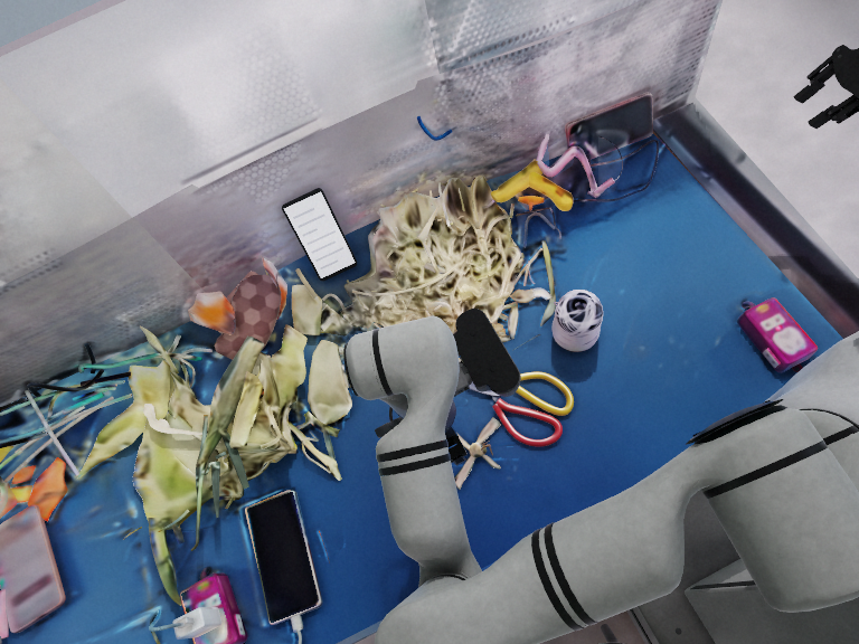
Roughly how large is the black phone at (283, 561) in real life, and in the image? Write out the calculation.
Real span ≈ 17.0 cm
Edge pixels: (269, 497), (296, 615)
Span in pixels = √((296 - 269)² + (615 - 497)²) = 121 px
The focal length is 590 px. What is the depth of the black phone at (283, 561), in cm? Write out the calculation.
Distance from the camera = focal length × real span / span in pixels = 590 × 17.0 / 121 = 82.9 cm
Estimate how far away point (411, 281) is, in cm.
99.3
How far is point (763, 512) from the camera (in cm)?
35.4
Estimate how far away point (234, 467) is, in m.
0.902
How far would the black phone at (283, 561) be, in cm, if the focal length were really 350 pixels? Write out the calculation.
Distance from the camera = focal length × real span / span in pixels = 350 × 17.0 / 121 = 49.2 cm
